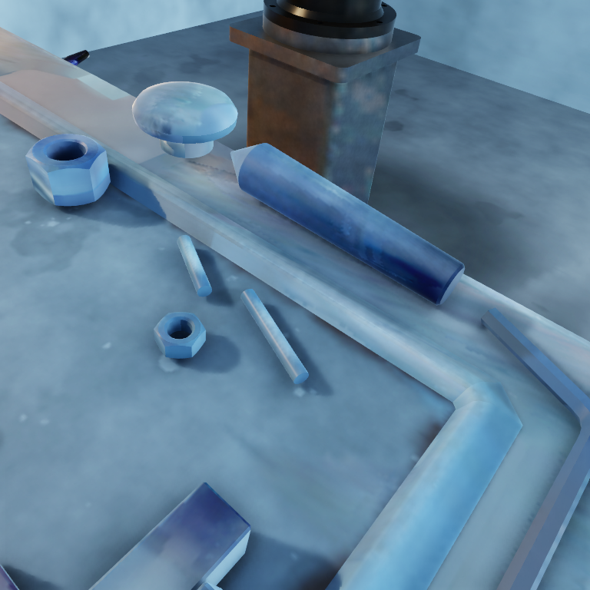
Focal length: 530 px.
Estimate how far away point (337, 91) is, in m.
0.52
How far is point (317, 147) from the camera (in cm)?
55.7
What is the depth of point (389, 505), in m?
0.13
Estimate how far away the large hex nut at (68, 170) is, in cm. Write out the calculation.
Real span ≈ 2.8 cm
Edge pixels: (62, 133), (74, 205)
Apparent span = √((74 − 62)² + (205 − 133)²) = 73 px
Distance from the camera = focal length × real span / apparent span = 530 × 2.8 / 73 = 20.3 cm
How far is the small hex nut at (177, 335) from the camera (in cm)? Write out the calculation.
Real span ≈ 1.5 cm
Edge pixels: (154, 335), (205, 335)
Apparent span = 205 − 154 = 51 px
Distance from the camera = focal length × real span / apparent span = 530 × 1.5 / 51 = 15.6 cm
